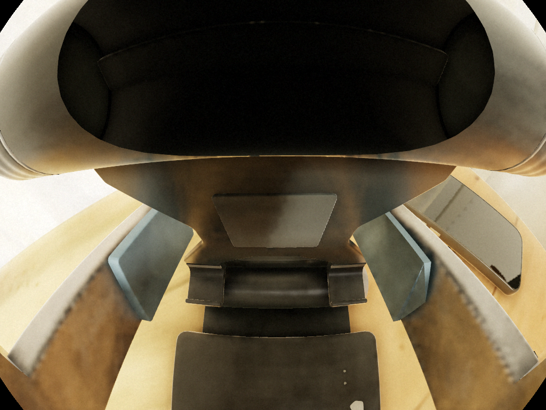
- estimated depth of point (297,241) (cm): 6.6
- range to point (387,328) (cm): 10.4
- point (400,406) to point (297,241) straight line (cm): 11.9
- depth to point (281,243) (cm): 6.7
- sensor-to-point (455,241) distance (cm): 12.6
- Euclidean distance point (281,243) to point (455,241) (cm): 14.7
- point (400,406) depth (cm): 7.2
